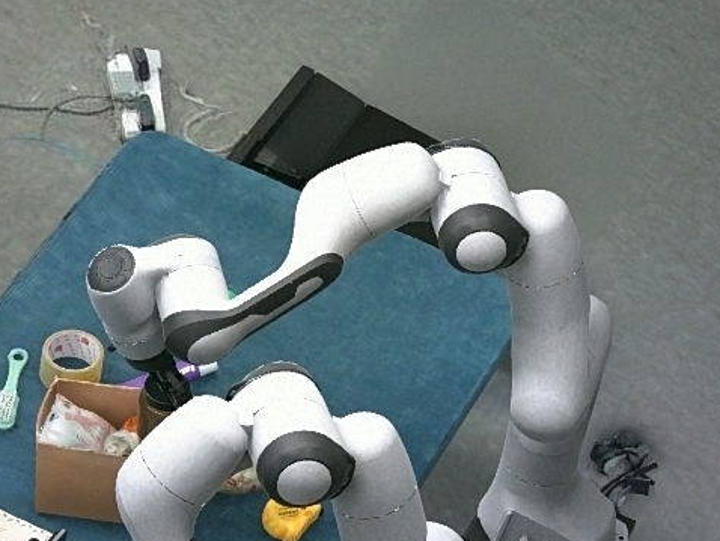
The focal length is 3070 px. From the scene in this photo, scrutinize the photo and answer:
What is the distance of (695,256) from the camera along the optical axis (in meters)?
6.105

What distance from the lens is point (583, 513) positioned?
14.583 feet

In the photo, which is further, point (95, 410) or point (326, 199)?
point (95, 410)

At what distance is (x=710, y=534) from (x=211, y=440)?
2.063 m

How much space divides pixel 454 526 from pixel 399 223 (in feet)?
5.139

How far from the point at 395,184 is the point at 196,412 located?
47.7 centimetres

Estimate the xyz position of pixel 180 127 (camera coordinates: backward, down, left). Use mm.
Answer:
(-6195, -289, 364)

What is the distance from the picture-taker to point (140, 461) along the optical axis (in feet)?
12.302

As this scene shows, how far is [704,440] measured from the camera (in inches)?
226.54

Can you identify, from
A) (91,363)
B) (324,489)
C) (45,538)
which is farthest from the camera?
(91,363)

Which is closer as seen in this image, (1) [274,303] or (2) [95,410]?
(1) [274,303]

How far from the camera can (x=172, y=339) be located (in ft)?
13.284

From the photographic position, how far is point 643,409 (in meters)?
5.793

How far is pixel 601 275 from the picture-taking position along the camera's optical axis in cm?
603.7

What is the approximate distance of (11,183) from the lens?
6.023 m

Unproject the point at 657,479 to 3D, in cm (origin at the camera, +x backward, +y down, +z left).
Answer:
(-567.0, 38.7, -55.0)

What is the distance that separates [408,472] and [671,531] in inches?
72.58
